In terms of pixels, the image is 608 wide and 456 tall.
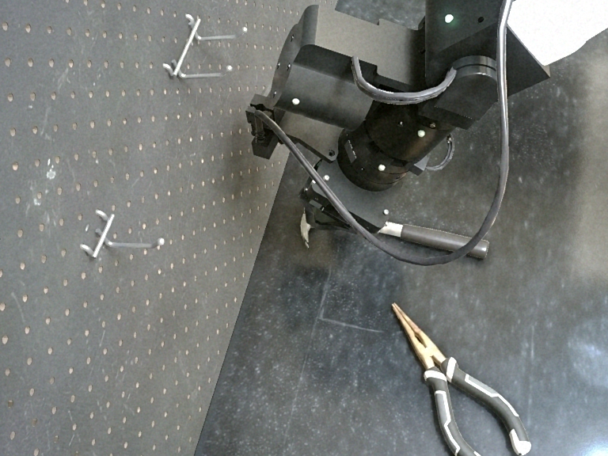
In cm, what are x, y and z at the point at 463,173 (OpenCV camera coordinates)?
(15.4, -5.2, 78.4)

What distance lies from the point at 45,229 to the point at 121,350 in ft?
0.38

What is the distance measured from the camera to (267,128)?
23.98 inches

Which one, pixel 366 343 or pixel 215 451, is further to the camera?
pixel 366 343

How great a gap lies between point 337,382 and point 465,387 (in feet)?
0.34

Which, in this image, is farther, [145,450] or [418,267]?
[418,267]

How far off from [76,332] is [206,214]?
0.594 feet

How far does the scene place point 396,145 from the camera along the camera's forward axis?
0.56 metres

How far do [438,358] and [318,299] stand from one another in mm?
117

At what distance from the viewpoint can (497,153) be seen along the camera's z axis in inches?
31.34

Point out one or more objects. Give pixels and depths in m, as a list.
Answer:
- hammer (427,238): 0.730 m

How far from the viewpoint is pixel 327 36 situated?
0.51 metres

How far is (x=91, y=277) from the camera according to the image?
1.640ft

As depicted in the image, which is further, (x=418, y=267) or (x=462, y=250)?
(x=418, y=267)

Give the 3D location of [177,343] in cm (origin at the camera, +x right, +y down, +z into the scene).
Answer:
(-9.4, 8.7, 60.9)

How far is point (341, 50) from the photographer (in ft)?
1.65

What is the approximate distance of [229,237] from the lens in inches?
26.97

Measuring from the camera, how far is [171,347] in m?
0.60
